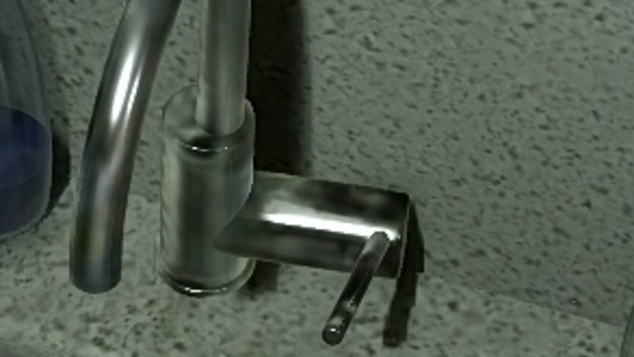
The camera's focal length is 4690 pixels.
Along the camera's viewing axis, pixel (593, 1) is eight feet out.
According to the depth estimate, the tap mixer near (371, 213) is eight feet from the camera.
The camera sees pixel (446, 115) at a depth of eight feet.
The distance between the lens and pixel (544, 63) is eight feet.
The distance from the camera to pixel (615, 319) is eight feet.
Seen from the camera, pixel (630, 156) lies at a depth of eight feet.
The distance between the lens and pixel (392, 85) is eight feet.
